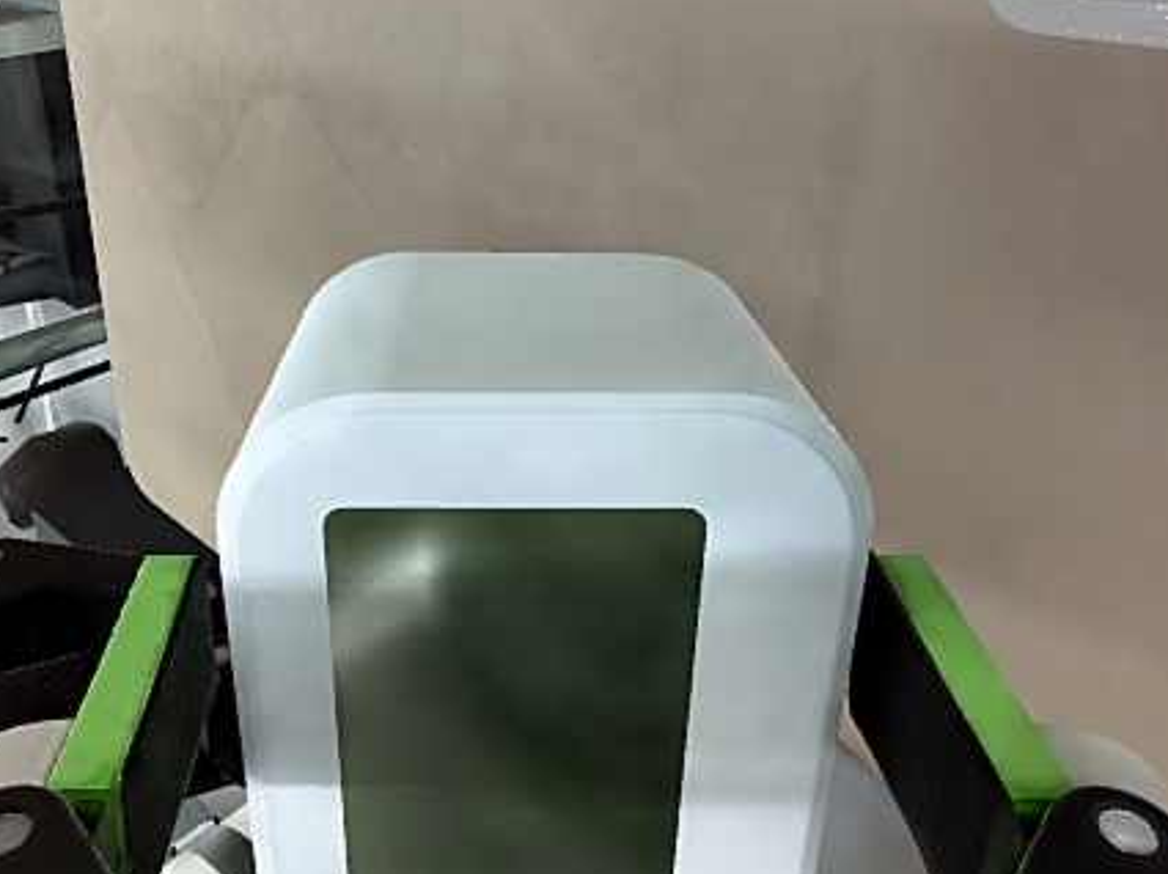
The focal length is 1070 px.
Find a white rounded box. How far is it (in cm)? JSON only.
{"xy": [562, 595], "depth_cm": 11.9}
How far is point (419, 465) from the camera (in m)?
0.113
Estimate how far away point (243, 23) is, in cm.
46.8
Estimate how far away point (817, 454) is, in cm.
11.2
